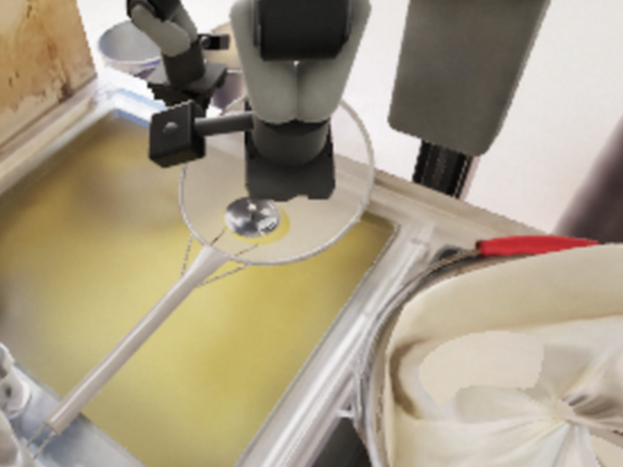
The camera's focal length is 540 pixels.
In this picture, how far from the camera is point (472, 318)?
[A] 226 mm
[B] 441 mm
B
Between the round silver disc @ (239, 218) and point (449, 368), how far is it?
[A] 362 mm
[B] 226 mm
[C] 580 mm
A
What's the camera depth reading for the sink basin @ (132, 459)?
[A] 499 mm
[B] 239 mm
A
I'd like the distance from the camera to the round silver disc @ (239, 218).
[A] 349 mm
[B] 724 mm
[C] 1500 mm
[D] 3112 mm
B
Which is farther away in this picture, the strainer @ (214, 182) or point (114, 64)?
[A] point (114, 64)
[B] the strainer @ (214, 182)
A
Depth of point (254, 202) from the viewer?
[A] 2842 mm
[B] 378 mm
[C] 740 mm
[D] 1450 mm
C
